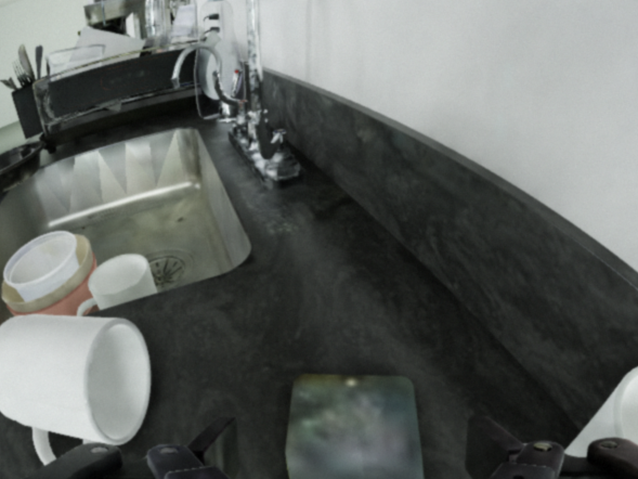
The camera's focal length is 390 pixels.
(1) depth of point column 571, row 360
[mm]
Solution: 186 millimeters
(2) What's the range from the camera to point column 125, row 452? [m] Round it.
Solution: 0.18 meters
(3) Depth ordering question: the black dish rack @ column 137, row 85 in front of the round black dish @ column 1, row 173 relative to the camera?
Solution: no
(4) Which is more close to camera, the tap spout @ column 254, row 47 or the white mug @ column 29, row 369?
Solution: the white mug
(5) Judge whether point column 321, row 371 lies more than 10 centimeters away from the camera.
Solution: yes
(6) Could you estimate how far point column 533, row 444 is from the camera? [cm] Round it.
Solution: 8 centimeters
